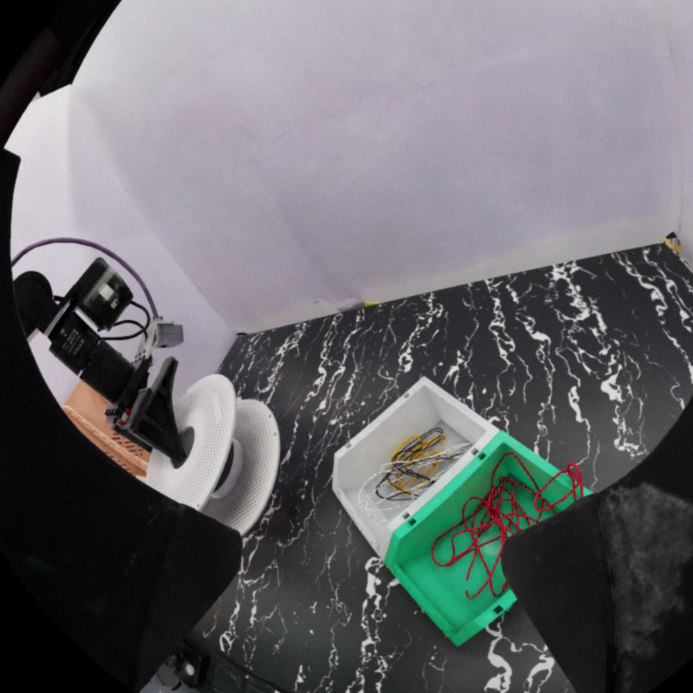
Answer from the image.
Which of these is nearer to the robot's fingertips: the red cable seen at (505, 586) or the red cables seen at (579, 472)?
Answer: red cables
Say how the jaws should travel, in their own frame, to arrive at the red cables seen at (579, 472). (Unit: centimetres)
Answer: 15.2 to the right, 4.5 down, 11.8 forward
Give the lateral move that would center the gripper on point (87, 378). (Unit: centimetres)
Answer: 32.8 to the left
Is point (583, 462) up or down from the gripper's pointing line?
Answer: down
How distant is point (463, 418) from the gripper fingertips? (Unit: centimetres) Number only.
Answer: 26.0
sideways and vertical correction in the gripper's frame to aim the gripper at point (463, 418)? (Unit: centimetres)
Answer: 8.5 to the right, 2.4 down
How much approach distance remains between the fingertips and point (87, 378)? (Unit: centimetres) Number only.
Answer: 14.6
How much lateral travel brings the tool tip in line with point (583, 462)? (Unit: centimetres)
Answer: 22.1 to the right
